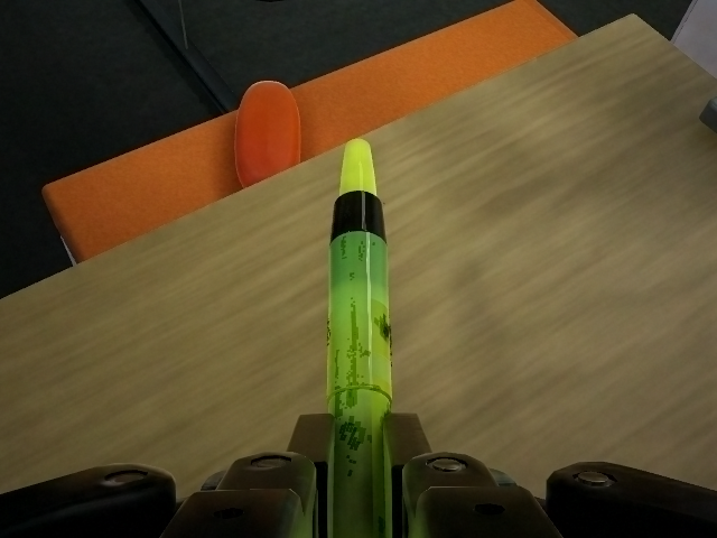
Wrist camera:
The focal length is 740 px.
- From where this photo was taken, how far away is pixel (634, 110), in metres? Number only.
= 0.286
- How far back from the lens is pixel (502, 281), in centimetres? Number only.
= 23.7
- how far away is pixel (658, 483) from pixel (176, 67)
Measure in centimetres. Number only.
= 130.6
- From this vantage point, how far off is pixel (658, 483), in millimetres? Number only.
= 92
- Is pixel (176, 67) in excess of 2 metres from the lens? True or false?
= false
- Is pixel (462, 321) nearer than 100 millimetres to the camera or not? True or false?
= false
